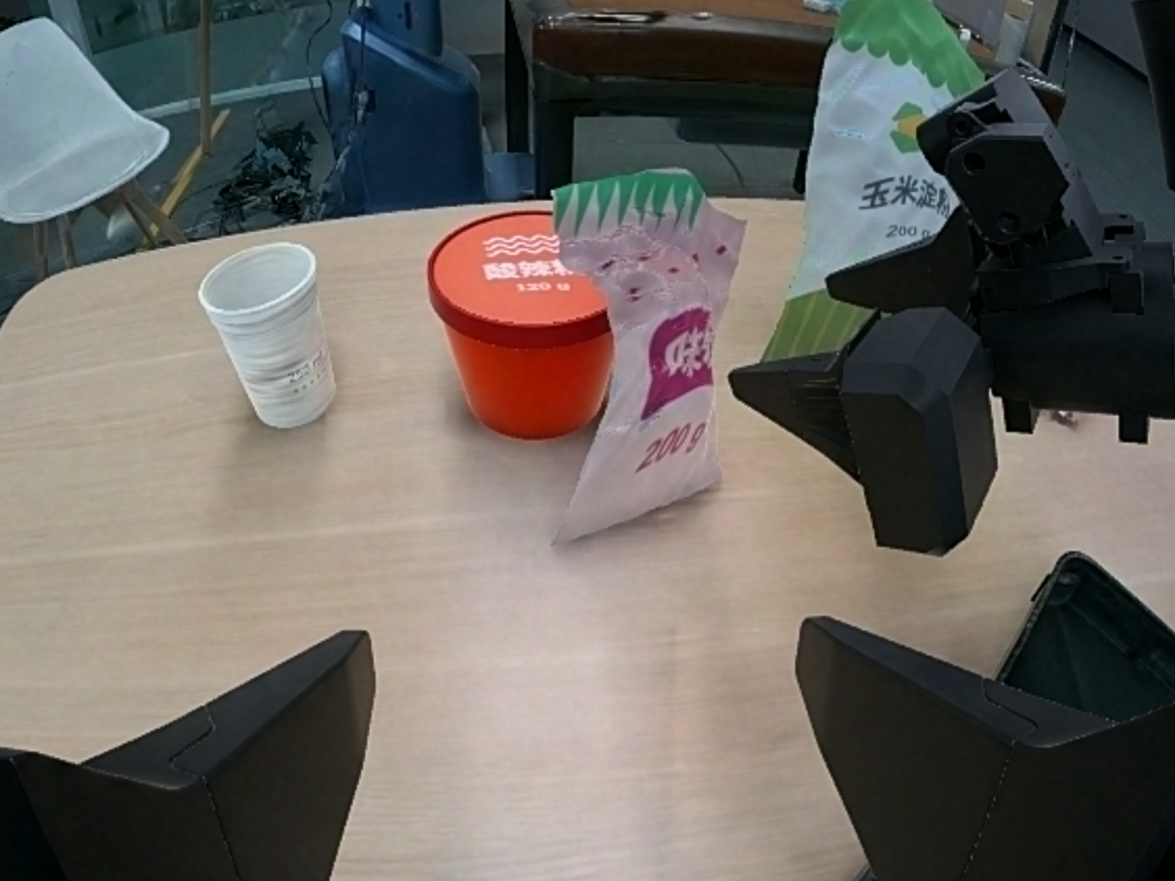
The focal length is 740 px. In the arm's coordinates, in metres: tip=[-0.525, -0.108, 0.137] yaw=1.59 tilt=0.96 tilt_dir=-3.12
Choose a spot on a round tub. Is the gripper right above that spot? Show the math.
Round tub: at (533, 391)
Spot straight below the gripper: (558, 878)
Offset right in the image ~ -0.007 m
Offset up in the image ~ 0.247 m
Image right, in the arm's axes = (cos(yaw), sin(yaw)) = (cos(1.59), sin(1.59)) = (-0.019, 1.000)
Image up, in the arm's axes = (-sin(yaw), cos(yaw)) = (-1.000, -0.019)
Move = offset right * image right + offset up * image up = -0.007 * (-0.019, 1.000) + 0.247 * (-1.000, -0.019) = (-0.247, -0.012) m
Target = tip + move = (-0.525, -0.108) + (-0.247, -0.012) = (-0.772, -0.120) m
Distance to move = sqrt((-0.247)**2 + (-0.012)**2) = 0.247 m
Lined up (within 0.02 m)? 0.247 >= 0.02, so no
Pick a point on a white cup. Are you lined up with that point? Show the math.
White cup: at (280, 366)
Spot straight below the gripper: (558, 878)
Offset right in the image ~ -0.156 m
Offset up in the image ~ 0.272 m
Image right, in the arm's axes = (cos(yaw), sin(yaw)) = (cos(1.59), sin(1.59)) = (-0.019, 1.000)
Image up, in the arm's axes = (-sin(yaw), cos(yaw)) = (-1.000, -0.019)
Move = offset right * image right + offset up * image up = -0.156 * (-0.019, 1.000) + 0.272 * (-1.000, -0.019) = (-0.269, -0.161) m
Target = tip + move = (-0.525, -0.108) + (-0.269, -0.161) = (-0.794, -0.269) m
Distance to move = sqrt((-0.269)**2 + (-0.161)**2) = 0.313 m
Lined up (within 0.02 m)? 0.313 >= 0.02, so no
